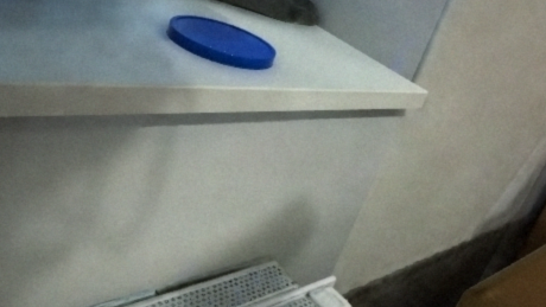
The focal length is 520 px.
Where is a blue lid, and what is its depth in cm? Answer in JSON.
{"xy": [229, 39], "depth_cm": 37.8}
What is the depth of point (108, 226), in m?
0.32
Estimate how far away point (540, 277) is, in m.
0.42
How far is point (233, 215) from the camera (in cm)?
40.2
